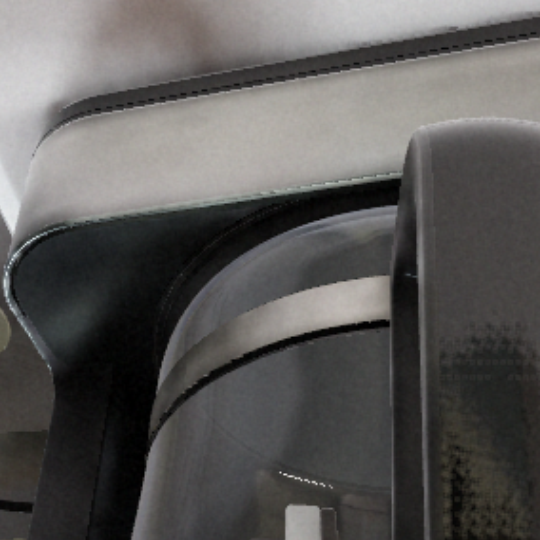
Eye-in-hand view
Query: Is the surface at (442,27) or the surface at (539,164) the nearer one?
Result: surface at (539,164)
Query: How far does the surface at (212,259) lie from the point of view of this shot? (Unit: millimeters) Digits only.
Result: 293
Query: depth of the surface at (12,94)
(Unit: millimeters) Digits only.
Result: 317
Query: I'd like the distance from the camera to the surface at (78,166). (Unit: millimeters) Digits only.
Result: 295
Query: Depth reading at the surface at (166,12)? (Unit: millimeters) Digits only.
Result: 295
